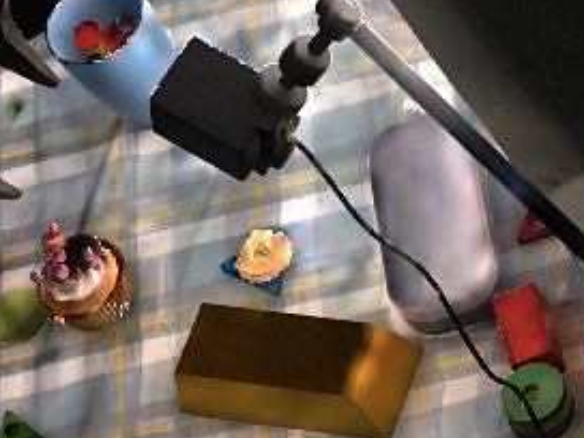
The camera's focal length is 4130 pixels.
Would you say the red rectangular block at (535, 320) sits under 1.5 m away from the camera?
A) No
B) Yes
A) No
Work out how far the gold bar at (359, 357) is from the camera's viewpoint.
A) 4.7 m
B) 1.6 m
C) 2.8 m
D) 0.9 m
C) 2.8 m
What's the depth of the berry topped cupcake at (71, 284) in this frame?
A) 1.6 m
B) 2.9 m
B) 2.9 m
